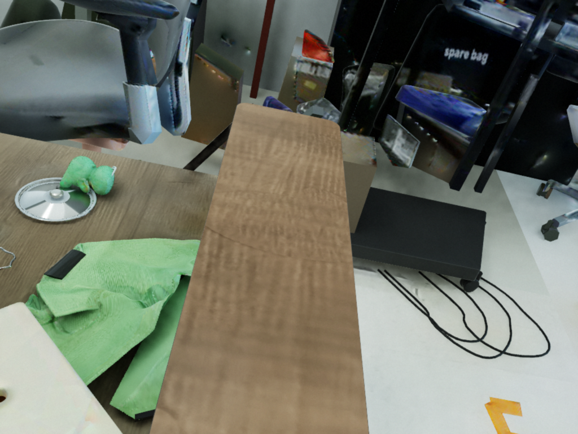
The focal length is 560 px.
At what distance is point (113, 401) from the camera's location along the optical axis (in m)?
0.499

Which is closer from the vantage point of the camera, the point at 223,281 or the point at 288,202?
the point at 223,281

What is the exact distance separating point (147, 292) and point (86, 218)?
16.0cm

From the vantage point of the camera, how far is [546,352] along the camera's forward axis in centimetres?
172.4

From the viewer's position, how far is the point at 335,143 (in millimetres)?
743

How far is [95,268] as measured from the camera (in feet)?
2.071

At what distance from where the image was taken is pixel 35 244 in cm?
65.4

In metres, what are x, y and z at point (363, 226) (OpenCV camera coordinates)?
(0.248, 0.031, 1.889)

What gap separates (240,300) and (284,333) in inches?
1.90

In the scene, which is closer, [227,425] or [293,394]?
[227,425]

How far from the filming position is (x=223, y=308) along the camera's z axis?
0.456 m

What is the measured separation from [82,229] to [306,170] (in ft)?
0.932

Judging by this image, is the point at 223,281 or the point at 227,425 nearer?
the point at 227,425

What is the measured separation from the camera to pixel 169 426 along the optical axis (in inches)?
14.24

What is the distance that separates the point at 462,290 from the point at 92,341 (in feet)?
5.106

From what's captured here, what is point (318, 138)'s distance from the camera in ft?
2.441

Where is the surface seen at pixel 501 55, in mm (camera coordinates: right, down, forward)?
(738, -562, 1960)
